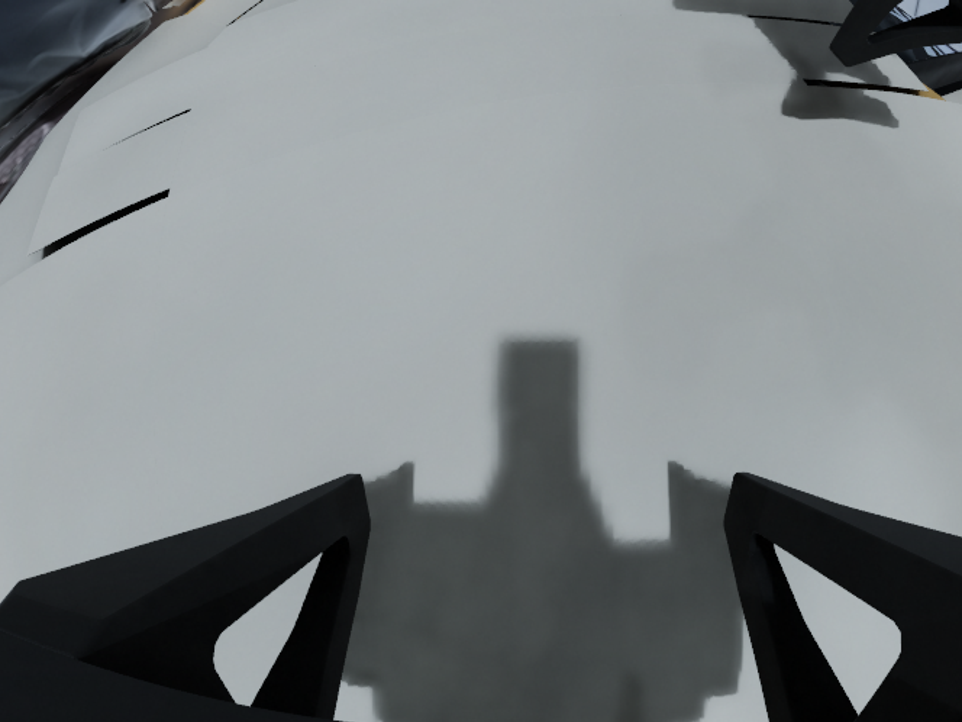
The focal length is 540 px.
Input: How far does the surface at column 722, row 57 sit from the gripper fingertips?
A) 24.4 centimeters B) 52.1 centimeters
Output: A) 24.4 centimeters
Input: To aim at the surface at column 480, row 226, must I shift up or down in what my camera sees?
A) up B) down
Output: A) up
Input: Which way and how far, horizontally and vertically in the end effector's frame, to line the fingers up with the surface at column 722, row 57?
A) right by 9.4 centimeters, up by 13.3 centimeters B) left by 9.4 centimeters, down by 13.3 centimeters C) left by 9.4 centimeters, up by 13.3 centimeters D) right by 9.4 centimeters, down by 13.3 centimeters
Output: A) right by 9.4 centimeters, up by 13.3 centimeters
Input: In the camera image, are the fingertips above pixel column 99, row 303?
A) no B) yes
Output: A) no
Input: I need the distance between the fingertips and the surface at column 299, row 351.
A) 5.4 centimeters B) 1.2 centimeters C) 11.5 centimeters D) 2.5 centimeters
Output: C) 11.5 centimeters
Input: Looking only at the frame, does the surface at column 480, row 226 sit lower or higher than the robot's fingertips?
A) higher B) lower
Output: A) higher
